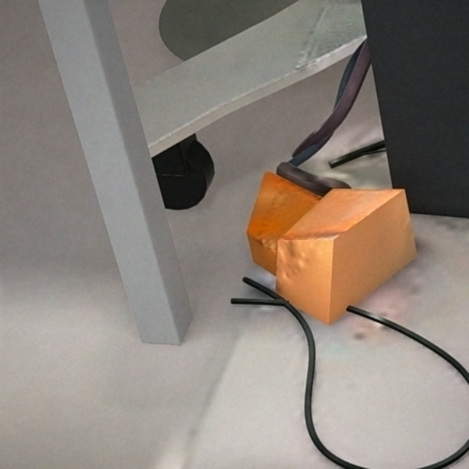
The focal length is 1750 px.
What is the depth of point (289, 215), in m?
1.631
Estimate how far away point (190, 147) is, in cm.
169.6
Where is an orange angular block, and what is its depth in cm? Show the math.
Position in the image: (338, 259)
Endpoints: (248, 241), (407, 263)
Apparent size = sqrt((407 - 248)^2 + (263 - 241)^2) = 161 px
True size ≈ 14.8 cm
Distance from the camera = focal length * true size / apparent size = 1750 * 14.8 / 161 = 160.9 cm
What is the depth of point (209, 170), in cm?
170.9
